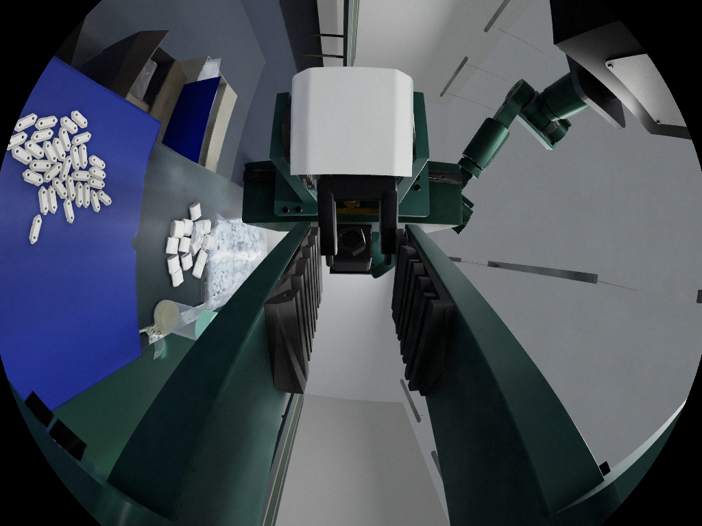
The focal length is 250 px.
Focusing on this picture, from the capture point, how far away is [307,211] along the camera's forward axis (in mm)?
143

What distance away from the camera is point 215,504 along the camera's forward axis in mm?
14

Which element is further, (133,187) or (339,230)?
(133,187)

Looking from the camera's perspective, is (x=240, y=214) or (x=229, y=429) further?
(x=240, y=214)

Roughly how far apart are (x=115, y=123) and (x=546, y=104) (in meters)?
0.768

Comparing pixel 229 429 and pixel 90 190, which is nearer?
pixel 229 429

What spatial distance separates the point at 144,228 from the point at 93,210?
0.125 meters

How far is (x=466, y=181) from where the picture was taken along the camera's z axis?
49.6cm

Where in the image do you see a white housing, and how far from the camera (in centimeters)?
(365, 105), 5.6 centimeters

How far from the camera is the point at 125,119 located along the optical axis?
21.4 centimetres

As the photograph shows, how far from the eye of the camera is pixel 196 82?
0.657m

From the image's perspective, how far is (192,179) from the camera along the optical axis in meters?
0.450

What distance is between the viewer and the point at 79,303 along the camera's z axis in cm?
18.8

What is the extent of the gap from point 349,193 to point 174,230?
0.504 m

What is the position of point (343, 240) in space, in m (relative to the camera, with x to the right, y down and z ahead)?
(-0.004, -0.013, 0.142)

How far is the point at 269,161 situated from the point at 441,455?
175 mm

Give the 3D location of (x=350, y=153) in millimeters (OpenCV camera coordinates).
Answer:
(0, -29, 61)

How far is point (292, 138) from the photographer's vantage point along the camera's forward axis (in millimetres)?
64
